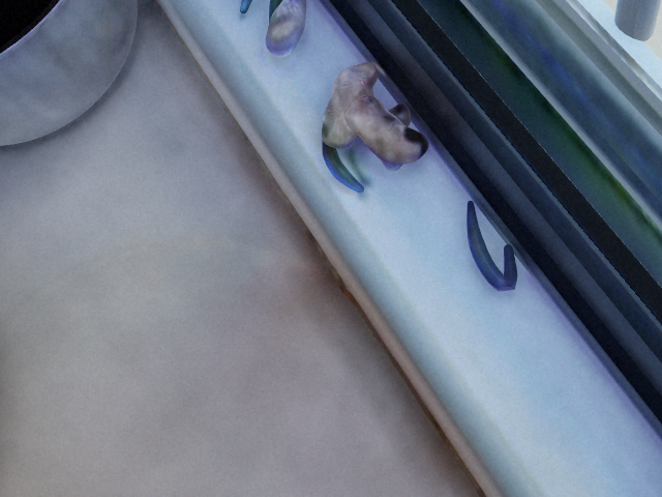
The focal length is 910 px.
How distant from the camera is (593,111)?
16.13 inches

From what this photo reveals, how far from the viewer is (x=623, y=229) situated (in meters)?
0.387

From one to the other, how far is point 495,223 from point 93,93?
0.299 metres

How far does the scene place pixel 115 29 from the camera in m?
0.580

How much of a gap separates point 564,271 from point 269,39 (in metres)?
0.205

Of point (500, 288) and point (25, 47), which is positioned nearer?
point (500, 288)

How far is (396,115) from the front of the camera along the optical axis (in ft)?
1.507

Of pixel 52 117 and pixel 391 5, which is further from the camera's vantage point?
pixel 52 117

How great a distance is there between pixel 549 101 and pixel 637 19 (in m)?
0.126

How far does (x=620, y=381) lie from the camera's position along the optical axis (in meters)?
0.397

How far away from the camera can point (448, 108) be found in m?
0.422

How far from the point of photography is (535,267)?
0.417m

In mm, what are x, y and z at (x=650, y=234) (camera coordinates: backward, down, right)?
(-384, -6, 135)

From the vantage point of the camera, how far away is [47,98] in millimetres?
565

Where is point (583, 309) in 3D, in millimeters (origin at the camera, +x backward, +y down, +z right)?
(-399, 27, 111)

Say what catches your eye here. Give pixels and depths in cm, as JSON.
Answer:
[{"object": "chilli", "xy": [338, 168], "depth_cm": 46.7}, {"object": "ginger", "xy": [387, 128], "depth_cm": 45.0}]

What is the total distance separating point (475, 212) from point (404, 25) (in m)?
0.096

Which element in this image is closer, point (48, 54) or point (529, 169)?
point (529, 169)
